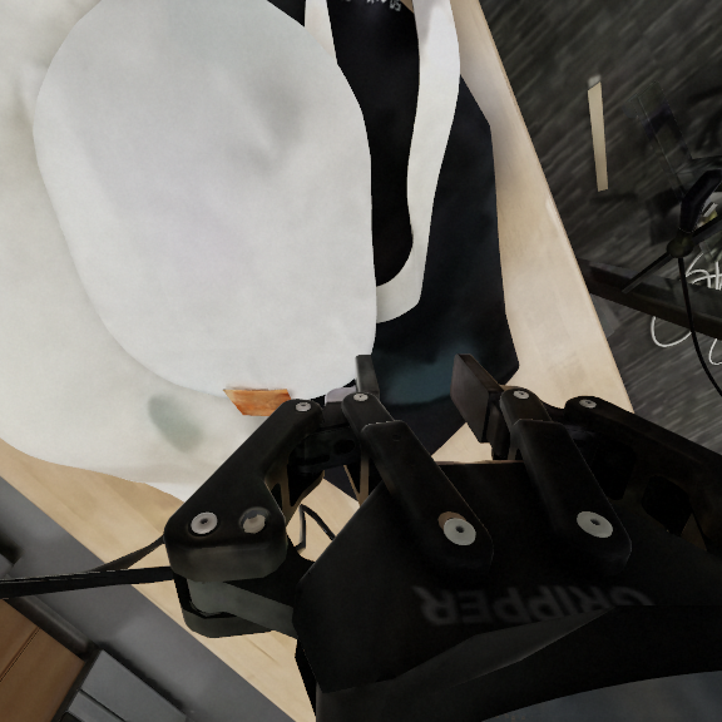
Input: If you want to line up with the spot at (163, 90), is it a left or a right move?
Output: left
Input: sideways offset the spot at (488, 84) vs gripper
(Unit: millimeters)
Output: 73 millimeters to the right
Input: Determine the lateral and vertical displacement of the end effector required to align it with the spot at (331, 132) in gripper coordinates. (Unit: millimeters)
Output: 35 millimeters to the left, 107 millimeters up
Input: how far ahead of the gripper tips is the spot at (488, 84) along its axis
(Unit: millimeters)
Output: 155 millimeters
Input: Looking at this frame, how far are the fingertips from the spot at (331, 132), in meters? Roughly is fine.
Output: 0.15 meters
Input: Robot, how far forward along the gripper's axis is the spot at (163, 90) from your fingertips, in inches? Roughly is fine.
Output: 3 inches
